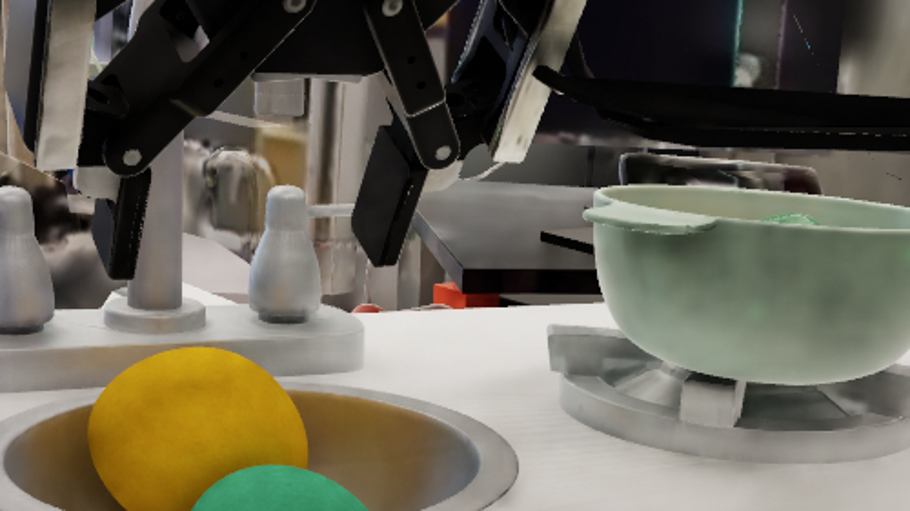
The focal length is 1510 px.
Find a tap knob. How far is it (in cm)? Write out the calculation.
Position in the image: (4, 295)
Endpoints: (3, 187), (16, 334)
Apparent size = √((16 - 3)² + (334 - 187)²) = 148 px
Physical size ≈ 5.1 cm
Distance = focal length · physical size / apparent size = 1510 · 5.1 / 148 = 52.0 cm
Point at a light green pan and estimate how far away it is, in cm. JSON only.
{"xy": [694, 282], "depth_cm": 44.5}
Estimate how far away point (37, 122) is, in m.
0.350
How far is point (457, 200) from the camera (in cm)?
201.6
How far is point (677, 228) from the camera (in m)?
0.428
